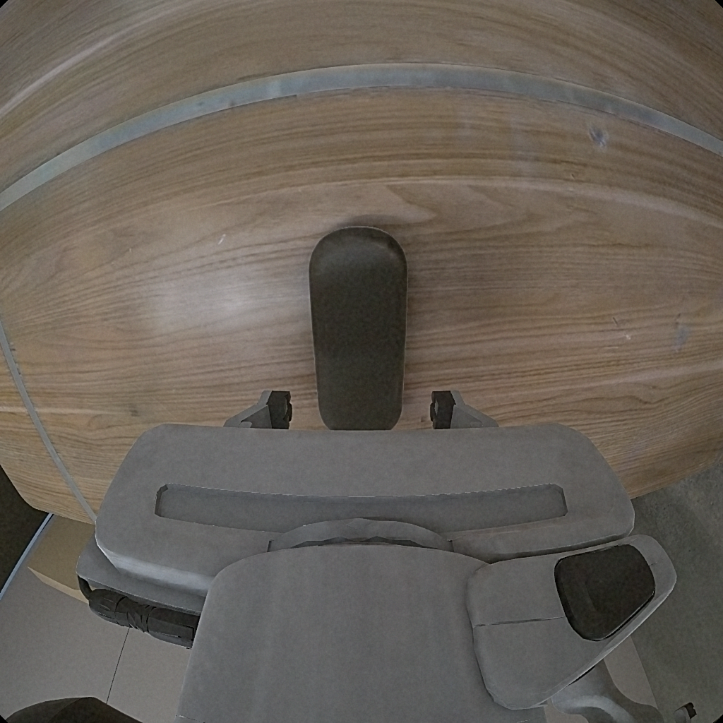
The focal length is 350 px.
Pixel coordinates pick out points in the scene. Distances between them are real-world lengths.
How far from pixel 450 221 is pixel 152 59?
263 mm

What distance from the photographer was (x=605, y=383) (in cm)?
28.8

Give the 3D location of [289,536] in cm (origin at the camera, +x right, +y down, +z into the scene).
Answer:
(-1.9, 4.7, 8.4)

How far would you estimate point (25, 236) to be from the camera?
207 millimetres

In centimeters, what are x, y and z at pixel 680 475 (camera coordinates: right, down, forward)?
(51.7, 18.5, 37.4)

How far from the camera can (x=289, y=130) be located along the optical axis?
7.68 inches

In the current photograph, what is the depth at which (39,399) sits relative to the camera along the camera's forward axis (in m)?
0.288

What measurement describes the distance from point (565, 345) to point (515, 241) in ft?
0.350

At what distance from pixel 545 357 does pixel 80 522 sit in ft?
6.004

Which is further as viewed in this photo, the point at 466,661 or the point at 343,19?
the point at 343,19

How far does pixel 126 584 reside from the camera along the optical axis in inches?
3.11

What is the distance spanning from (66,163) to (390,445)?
333mm

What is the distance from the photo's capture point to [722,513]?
45.8 cm

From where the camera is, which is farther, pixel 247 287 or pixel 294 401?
pixel 294 401

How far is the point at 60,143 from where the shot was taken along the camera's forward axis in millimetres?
175

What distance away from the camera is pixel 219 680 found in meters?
0.039

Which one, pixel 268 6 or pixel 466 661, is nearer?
pixel 466 661

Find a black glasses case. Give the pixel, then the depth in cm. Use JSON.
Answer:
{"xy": [369, 393], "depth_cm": 24.5}
